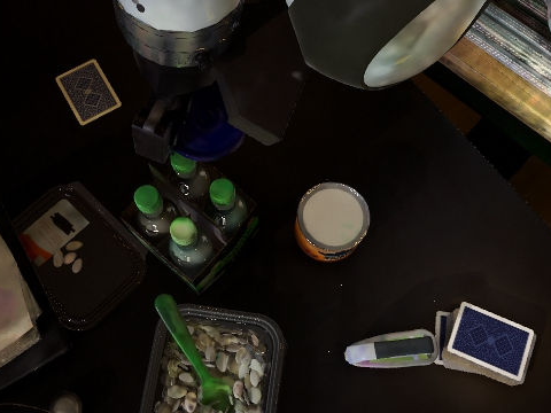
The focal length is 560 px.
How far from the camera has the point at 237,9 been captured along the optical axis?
0.358m

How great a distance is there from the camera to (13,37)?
0.803 m

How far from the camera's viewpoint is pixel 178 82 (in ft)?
1.379

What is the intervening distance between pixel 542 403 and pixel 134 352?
484 mm

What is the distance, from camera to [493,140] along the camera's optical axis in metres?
0.863

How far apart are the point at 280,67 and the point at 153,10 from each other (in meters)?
0.103

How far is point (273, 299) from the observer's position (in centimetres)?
69.5

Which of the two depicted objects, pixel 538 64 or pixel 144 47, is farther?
pixel 538 64

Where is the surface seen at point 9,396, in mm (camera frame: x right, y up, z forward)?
(-314, -225, 647)

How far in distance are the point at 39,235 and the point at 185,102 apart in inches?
13.69

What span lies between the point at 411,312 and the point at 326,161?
0.734 feet

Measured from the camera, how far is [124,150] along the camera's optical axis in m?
0.752

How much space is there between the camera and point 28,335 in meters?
0.611

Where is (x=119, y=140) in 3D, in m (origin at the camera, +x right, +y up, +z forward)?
(-0.213, 0.090, 0.757)

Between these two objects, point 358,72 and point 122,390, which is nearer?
point 358,72

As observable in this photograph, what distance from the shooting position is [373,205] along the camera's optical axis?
2.424ft

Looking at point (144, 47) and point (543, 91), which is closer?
point (144, 47)
